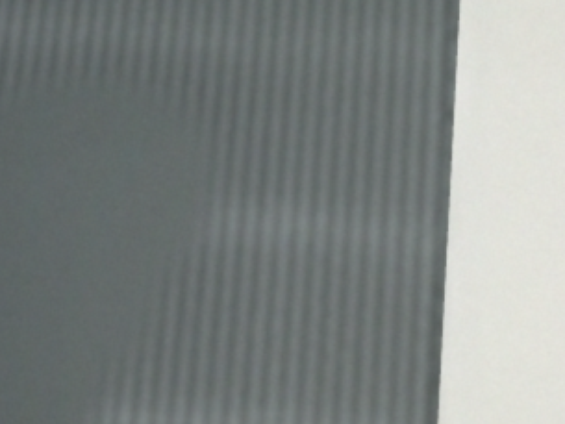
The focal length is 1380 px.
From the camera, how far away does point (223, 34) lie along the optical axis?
15.5cm

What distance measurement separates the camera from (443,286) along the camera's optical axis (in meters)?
0.142

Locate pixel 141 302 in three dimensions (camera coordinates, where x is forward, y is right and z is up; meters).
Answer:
(0.147, -0.015, -0.010)

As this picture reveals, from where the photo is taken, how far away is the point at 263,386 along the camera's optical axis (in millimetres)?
142

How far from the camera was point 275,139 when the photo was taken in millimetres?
150

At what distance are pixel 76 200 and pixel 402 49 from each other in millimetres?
39

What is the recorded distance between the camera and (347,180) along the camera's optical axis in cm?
14.7

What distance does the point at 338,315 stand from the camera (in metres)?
0.143

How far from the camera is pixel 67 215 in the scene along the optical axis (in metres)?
0.151

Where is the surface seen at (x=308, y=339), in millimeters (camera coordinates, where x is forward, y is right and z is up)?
(143, 3, -13)

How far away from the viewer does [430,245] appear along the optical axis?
14.4 centimetres

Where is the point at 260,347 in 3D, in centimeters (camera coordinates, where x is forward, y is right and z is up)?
(14.3, -0.2, -1.4)

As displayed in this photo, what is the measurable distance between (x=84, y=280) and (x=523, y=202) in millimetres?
47

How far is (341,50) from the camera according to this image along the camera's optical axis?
15.2cm

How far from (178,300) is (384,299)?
0.022 meters
